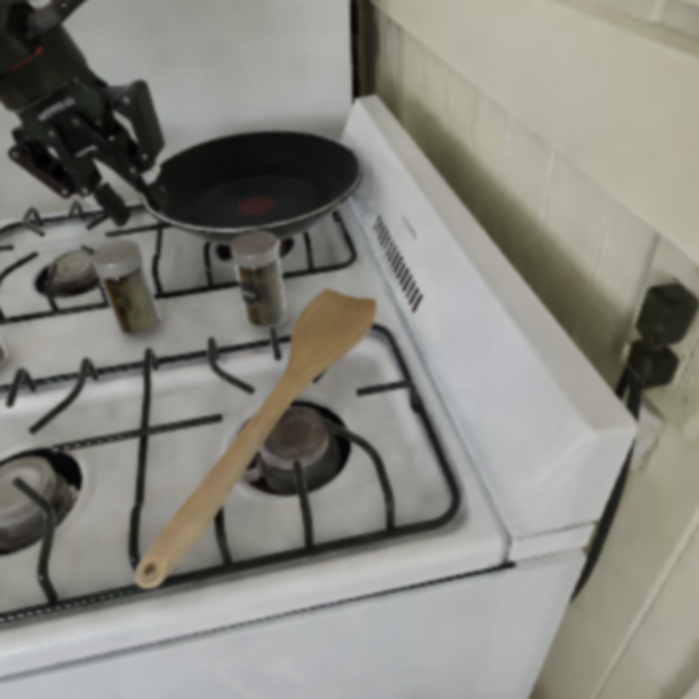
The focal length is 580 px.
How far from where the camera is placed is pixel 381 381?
0.561 m

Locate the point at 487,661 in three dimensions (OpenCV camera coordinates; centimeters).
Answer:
(11.8, 26.9, 53.0)

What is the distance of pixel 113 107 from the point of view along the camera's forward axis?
432 millimetres

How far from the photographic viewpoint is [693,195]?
32.3 centimetres

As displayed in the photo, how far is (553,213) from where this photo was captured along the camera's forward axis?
0.513 meters

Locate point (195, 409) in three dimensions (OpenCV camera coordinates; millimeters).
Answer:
(-145, 55, 543)

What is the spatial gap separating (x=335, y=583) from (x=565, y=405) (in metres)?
0.190

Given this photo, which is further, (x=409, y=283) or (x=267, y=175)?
(x=267, y=175)

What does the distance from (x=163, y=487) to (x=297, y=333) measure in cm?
17.2

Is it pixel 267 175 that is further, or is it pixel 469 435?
pixel 267 175

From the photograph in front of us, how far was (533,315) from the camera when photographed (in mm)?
429

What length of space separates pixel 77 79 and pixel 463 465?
41.7 cm

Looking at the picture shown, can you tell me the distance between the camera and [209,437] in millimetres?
518

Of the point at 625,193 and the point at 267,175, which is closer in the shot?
the point at 625,193

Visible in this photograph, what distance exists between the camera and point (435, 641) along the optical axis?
478 millimetres

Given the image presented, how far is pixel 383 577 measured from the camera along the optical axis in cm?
40.5

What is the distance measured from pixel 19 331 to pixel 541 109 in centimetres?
54.8

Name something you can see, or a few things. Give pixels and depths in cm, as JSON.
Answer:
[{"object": "spice shaker", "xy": [263, 279], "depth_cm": 54.1}, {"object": "wooden utensil", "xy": [309, 353], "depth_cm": 49.9}, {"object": "stove grate", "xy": [389, 529], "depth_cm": 41.9}]
